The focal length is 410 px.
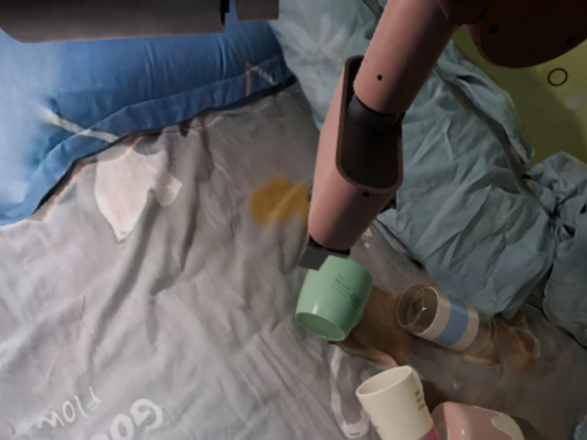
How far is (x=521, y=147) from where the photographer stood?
2.420 ft

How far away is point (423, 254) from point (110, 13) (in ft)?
2.094

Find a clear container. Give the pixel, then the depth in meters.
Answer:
[430, 307], 0.591 meters

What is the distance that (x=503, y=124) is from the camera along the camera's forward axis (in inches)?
28.30

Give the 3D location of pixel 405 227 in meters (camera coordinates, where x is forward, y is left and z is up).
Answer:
(0.698, -0.193, -0.012)

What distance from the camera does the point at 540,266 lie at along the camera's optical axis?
2.268 feet

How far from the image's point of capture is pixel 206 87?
64.3 centimetres

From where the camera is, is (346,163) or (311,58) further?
(311,58)

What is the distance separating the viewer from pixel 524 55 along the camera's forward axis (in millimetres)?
167

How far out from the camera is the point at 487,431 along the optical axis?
0.506 meters

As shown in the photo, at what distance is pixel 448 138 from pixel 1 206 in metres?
0.628

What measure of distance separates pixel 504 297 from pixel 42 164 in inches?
28.31

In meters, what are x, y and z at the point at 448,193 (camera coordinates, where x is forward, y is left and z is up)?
(0.675, -0.257, 0.045)

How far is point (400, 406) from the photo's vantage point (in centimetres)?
49.2

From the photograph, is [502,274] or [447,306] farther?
[502,274]

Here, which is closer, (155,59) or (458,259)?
(155,59)

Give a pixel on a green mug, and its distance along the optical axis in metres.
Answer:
[333, 309], 0.514 metres

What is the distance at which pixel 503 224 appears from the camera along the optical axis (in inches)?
27.38

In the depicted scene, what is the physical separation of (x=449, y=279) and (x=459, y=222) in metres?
0.106
